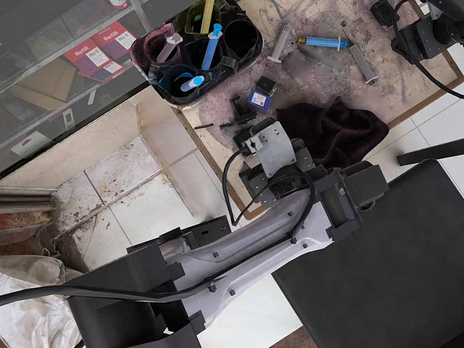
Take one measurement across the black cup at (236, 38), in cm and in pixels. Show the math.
Physical span ≈ 6.4 cm
Edges: (224, 42), (257, 32)
Span in the image = √((257 - 224)² + (42 - 32)²) = 34 px
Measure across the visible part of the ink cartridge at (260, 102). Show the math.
Physical span ≈ 4.3 cm
Edges: (248, 97), (269, 106)
Span in the image = √((269 - 248)² + (106 - 97)²) = 23 px
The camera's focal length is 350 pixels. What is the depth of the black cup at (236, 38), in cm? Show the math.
Depth = focal length × physical span / span in the image = 350 × 6.4 / 34 = 65.9 cm
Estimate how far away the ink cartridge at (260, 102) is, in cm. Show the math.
Depth = focal length × physical span / span in the image = 350 × 4.3 / 23 = 65.4 cm
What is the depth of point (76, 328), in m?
1.105
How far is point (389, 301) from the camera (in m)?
0.896
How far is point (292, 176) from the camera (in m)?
0.499
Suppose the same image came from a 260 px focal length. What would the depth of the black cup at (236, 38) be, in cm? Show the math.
Depth = focal length × physical span / span in the image = 260 × 6.4 / 34 = 48.9 cm
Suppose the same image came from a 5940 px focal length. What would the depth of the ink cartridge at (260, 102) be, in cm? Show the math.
Depth = focal length × physical span / span in the image = 5940 × 4.3 / 23 = 1110.5 cm
